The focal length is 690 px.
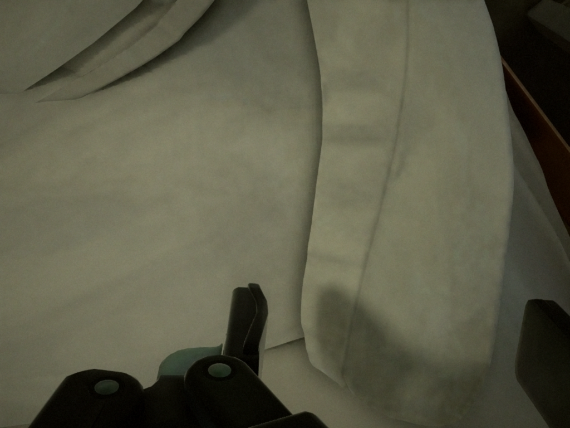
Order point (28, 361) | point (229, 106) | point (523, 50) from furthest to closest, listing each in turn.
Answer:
1. point (523, 50)
2. point (28, 361)
3. point (229, 106)

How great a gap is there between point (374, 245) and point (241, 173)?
4.2 centimetres

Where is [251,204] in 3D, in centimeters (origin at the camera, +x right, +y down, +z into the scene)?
(-1.0, -0.3, 19.6)

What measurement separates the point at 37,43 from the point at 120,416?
0.113 m

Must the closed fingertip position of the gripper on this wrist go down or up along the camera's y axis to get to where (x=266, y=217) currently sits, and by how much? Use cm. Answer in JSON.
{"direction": "up", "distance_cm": 2.5}

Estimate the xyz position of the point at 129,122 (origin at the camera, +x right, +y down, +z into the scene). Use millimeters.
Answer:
(-44, -26, 196)

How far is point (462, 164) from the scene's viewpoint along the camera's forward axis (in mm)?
175

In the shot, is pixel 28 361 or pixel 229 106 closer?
pixel 229 106

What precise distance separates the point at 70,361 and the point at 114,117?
0.079 m

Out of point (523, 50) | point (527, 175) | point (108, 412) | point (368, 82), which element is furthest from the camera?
point (523, 50)

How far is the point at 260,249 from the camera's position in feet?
0.662

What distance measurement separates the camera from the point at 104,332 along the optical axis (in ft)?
0.700

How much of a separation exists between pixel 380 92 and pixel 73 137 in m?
0.088

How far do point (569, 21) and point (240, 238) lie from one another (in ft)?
1.896

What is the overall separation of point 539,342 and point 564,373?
1.4 centimetres

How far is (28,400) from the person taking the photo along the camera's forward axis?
0.227 meters

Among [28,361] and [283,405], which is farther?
[28,361]

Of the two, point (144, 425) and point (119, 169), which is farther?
point (119, 169)

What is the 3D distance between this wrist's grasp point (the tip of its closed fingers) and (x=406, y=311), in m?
0.012

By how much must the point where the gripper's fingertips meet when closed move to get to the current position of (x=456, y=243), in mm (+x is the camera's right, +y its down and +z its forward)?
(19, -18, 5)

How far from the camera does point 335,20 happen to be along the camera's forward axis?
17.0 centimetres

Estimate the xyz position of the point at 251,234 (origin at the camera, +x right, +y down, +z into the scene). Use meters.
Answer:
(-0.010, 0.006, 0.199)

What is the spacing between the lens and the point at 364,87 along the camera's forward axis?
174 mm

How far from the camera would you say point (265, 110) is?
0.636 feet

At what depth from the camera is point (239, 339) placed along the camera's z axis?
0.135 meters

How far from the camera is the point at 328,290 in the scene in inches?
7.68

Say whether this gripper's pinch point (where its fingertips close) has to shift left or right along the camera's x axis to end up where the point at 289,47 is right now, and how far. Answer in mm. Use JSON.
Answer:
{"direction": "left", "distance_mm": 25}
